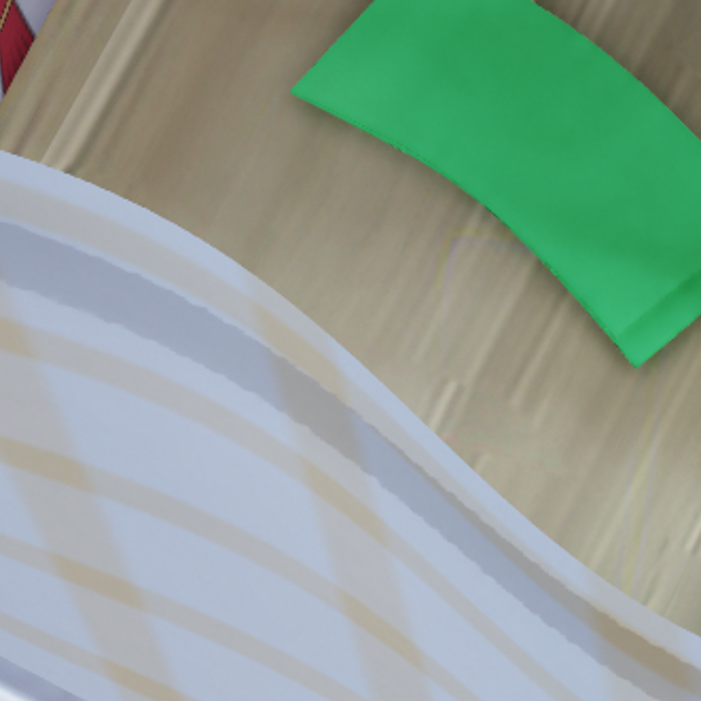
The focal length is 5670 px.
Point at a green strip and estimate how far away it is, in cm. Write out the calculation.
Pixel: (680, 223)
Edge pixels: (496, 217), (620, 63)
Size in pixels = √((620 − 496)² + (217 − 63)²) = 198 px
Physical size ≈ 6.0 cm
Distance = focal length × physical size ÷ size in pixels = 5670 × 6.0 ÷ 198 = 171.8 cm
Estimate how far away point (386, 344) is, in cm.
164.1
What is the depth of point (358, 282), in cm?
164.7
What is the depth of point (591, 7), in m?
1.674
